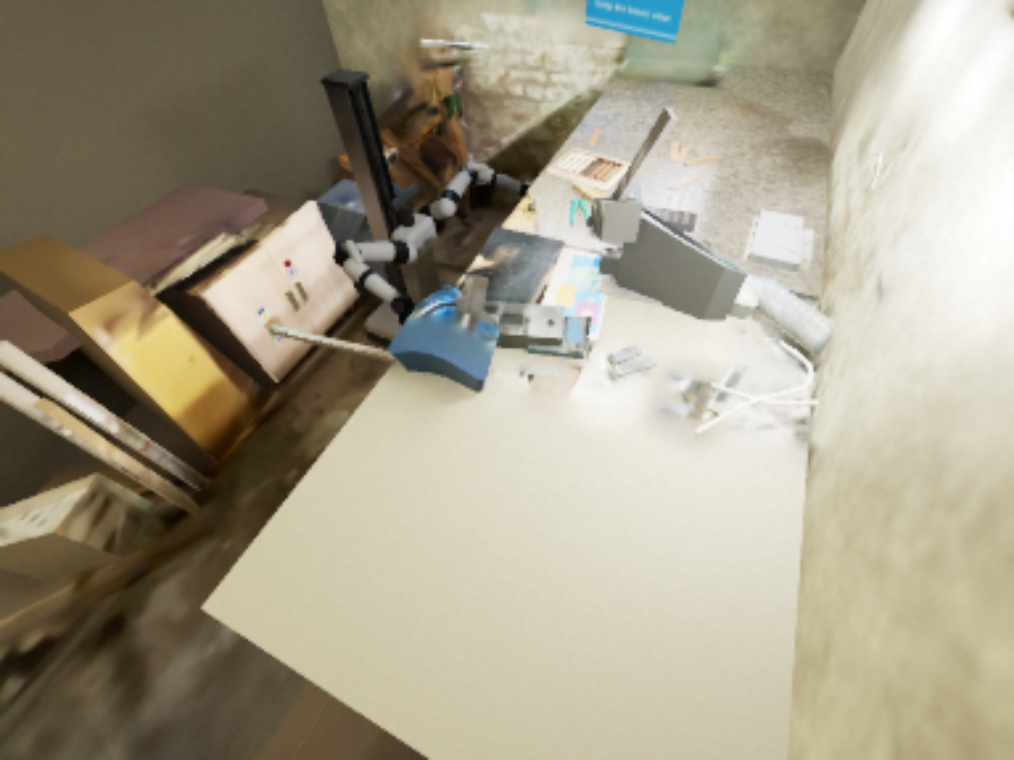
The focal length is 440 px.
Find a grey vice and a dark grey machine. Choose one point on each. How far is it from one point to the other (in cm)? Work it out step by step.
Grey vice: pixel (566, 341), depth ≈ 106.2 cm
Dark grey machine: pixel (664, 262), depth ≈ 105.6 cm
Gap across the image ≈ 30.3 cm
Depth gap = 106.2 − 105.6 = 0.6 cm
Total distance = √(gap across the image² + depth gap²) = √(30.3² + 0.6²) = 30.3 cm
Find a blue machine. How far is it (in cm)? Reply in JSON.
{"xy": [460, 347], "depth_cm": 97.1}
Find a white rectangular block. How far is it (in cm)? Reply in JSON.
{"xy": [785, 230], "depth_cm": 124.2}
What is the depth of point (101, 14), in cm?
166.1
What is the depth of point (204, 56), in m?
2.017
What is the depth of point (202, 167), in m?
2.156
